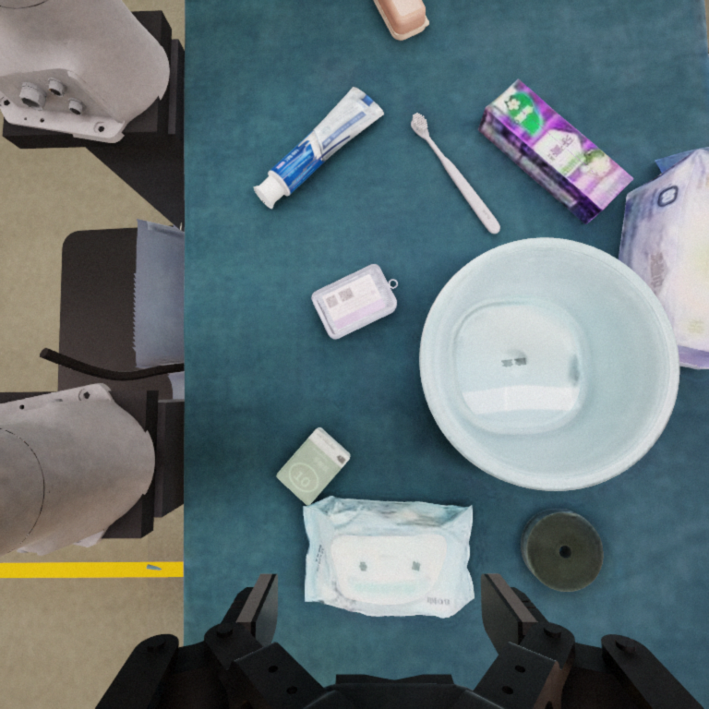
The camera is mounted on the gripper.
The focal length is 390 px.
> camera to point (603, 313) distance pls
Roughly 44.8 centimetres
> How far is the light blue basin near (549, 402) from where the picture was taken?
Roughly 46.8 centimetres
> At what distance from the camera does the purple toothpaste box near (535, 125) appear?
Roughly 46.5 centimetres
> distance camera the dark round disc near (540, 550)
Roughly 44.0 centimetres
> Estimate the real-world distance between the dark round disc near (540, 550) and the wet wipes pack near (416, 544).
Roughly 15.0 centimetres
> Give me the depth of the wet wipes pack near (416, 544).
Roughly 40.9 centimetres
